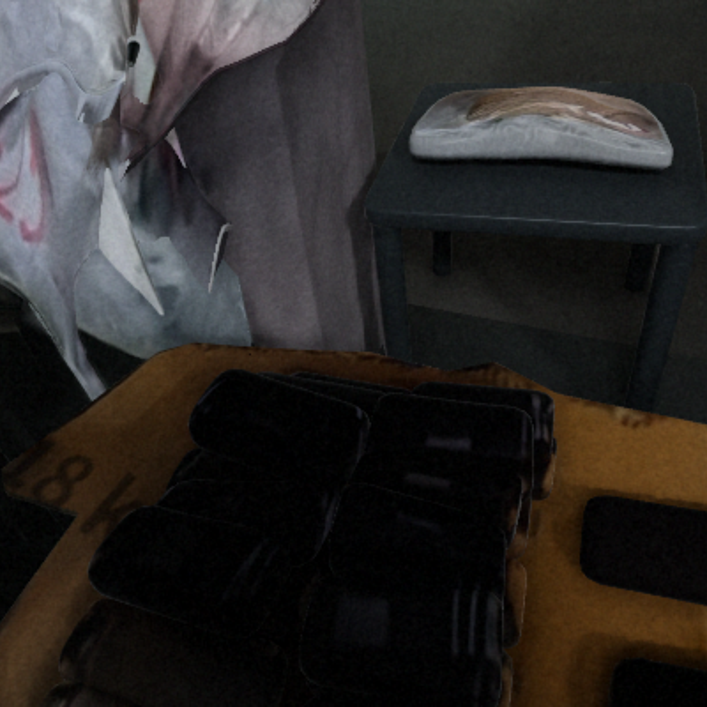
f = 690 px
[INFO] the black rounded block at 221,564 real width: 4.0 cm
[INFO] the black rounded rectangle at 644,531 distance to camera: 28.6 cm
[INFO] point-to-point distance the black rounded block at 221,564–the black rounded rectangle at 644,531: 17.2 cm
